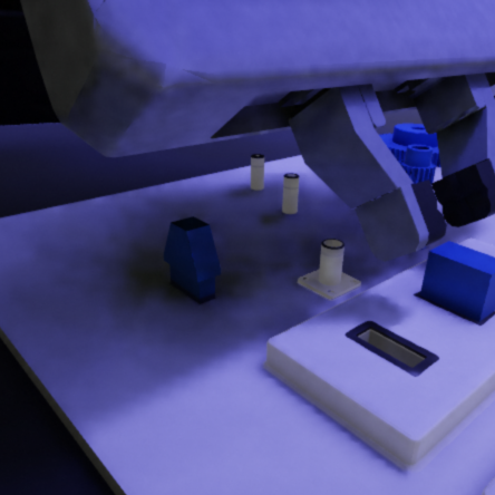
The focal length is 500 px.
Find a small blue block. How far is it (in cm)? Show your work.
Position in the image: (195, 254)
Edge pixels: (181, 219), (202, 303)
Size in pixels = √((202 − 181)² + (303 − 219)²) = 87 px
Real size ≈ 2.9 cm
Depth = focal length × real size / size in pixels = 500 × 2.9 / 87 = 16.7 cm
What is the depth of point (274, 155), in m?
0.376
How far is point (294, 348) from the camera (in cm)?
13.8
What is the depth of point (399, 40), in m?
0.134
